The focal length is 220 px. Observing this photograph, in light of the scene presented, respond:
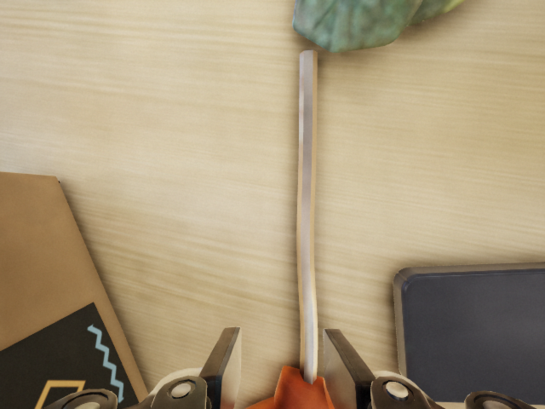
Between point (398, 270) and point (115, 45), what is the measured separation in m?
0.202

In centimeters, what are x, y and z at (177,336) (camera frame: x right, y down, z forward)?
(-5.7, 7.9, 13.4)

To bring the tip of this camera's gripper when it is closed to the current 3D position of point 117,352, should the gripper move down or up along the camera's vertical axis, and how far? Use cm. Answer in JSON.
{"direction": "down", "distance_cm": 2.1}

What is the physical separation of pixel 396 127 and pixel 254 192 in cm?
7.9

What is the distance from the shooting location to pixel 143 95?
0.426 feet

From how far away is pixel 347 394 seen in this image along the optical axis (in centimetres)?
6.5

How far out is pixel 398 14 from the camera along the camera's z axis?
8.5 cm

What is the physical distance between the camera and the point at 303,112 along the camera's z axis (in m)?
0.109

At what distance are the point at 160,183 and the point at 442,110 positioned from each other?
0.500ft

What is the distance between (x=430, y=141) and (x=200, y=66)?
12.6cm

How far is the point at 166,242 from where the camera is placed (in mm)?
132

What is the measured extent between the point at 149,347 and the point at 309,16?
0.201m

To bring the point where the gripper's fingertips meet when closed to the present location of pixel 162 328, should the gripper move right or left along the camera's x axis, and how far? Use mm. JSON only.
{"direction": "left", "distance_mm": 71}

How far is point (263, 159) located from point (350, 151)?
0.045m

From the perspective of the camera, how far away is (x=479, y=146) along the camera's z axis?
0.342 feet

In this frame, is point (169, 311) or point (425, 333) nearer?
point (425, 333)

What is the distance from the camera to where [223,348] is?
2.98 inches

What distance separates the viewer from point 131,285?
0.449ft

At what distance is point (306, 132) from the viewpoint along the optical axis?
109mm

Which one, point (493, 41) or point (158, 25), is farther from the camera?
point (158, 25)

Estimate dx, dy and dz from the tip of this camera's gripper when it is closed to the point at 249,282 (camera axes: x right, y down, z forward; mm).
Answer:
(-17, -19, 30)

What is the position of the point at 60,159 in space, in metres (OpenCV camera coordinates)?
(-0.135, -0.028, 0.141)

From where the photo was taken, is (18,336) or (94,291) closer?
(18,336)

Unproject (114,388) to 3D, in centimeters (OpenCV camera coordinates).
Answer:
(-8.4, 9.8, 11.8)

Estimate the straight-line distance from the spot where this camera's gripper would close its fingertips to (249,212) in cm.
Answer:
6.7
